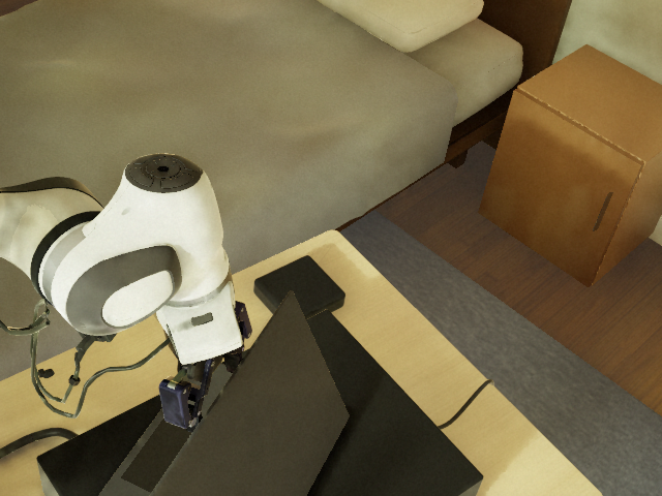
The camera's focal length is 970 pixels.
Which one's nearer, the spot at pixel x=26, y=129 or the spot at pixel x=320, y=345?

spot at pixel x=320, y=345

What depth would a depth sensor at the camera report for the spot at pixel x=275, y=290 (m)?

1.58

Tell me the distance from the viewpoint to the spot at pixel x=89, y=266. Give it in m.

0.85

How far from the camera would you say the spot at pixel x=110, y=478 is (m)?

1.25

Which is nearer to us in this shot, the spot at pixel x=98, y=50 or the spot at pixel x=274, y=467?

spot at pixel x=274, y=467

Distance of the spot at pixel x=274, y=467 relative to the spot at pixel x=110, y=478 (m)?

0.23

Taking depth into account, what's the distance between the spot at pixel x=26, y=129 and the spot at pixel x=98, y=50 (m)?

0.41

